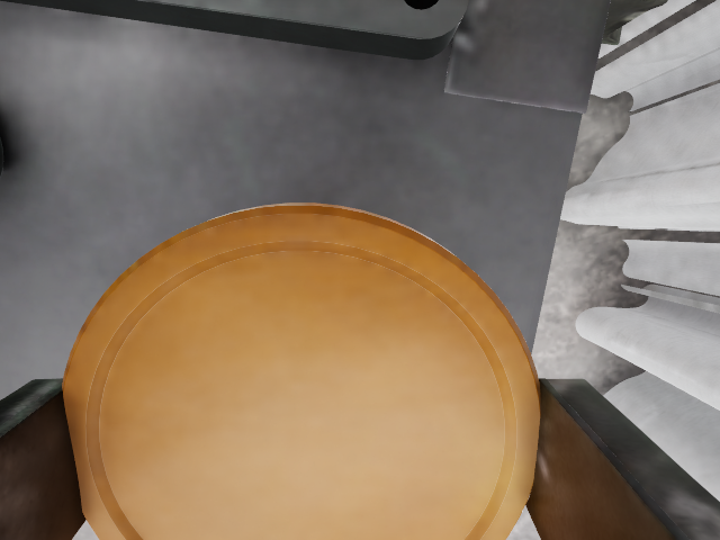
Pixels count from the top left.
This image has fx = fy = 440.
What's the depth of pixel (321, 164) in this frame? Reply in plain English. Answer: Close to 13.5 centimeters.
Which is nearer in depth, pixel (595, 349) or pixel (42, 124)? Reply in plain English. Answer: Pixel (42, 124).
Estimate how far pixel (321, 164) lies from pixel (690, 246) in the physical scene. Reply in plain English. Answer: It's about 86.0 centimeters.
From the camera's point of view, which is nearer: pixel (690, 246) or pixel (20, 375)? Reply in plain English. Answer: pixel (20, 375)
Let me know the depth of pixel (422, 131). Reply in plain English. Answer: 13.4 centimeters or so.
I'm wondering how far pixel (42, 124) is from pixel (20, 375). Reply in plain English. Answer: My estimate is 8.3 centimeters.
